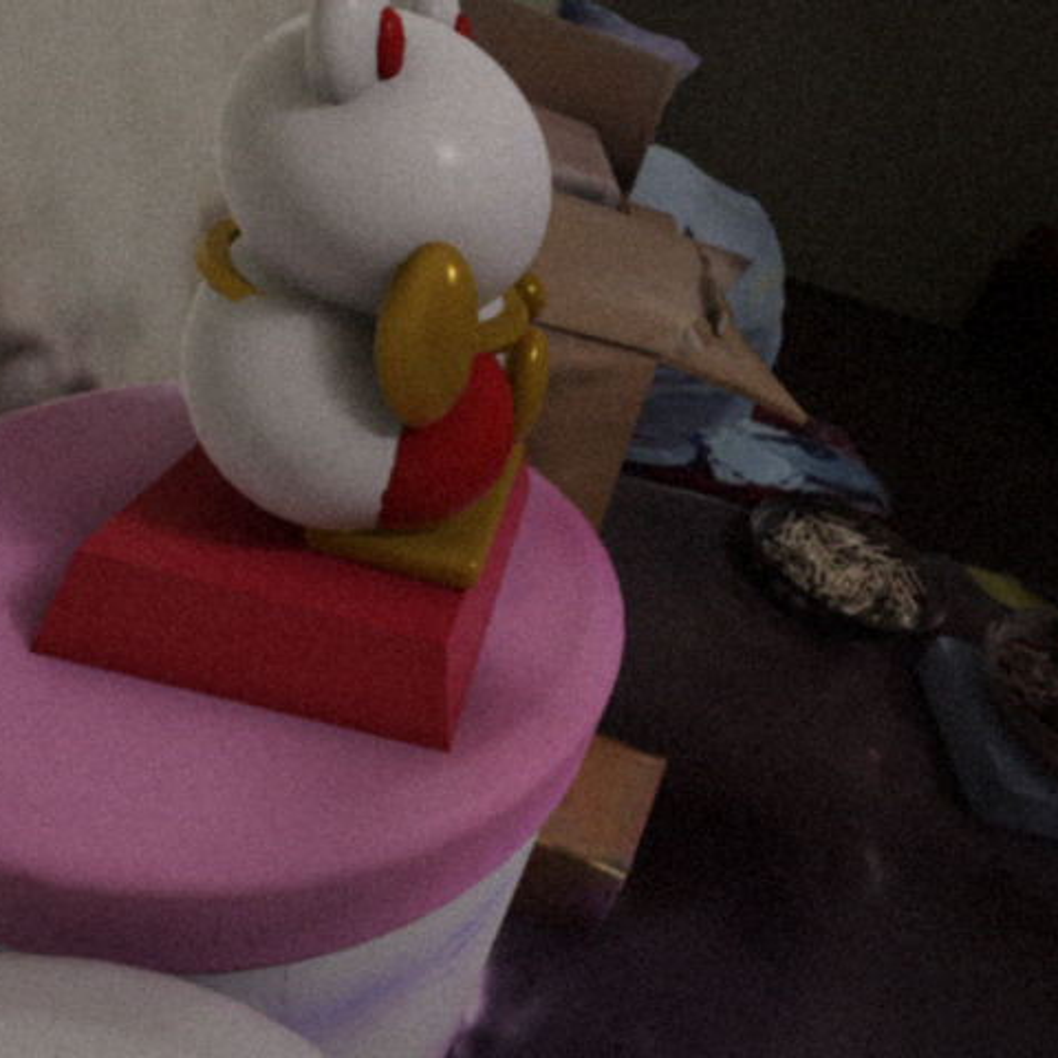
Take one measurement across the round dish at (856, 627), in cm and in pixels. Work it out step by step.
True span ≈ 14.0 cm
Edge pixels: (750, 515), (936, 627)
Span in the image = √((936 - 750)² + (627 - 515)²) = 217 px
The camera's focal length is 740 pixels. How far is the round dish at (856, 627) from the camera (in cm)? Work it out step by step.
Depth = focal length · true span / span in the image = 740 · 14.0 / 217 = 47.7 cm
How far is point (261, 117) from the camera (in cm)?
7.9
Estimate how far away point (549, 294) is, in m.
0.255
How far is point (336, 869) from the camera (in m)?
0.097
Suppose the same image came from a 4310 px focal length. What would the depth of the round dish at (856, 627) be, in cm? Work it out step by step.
Depth = focal length · true span / span in the image = 4310 · 14.0 / 217 = 278.1 cm
